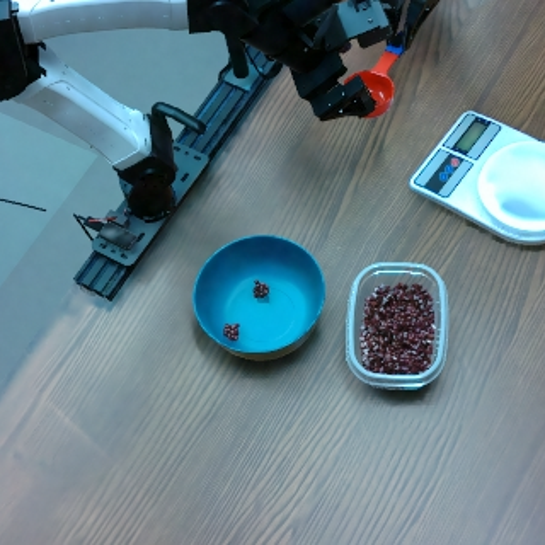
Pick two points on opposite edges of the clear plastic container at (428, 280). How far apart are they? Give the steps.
Physical span ≈ 12.3 cm
Edges: (345, 326), (447, 326)
Apparent span = 447 - 345 = 102 px
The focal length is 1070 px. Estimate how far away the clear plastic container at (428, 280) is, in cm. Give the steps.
Distance = focal length * physical span / apparent span = 1070 * 12.3 / 102 = 129.0 cm
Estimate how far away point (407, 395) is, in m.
1.333
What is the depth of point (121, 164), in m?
1.333
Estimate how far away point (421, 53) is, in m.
1.591
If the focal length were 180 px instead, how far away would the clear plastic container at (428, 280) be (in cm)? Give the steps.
Distance = focal length * physical span / apparent span = 180 * 12.3 / 102 = 21.7 cm
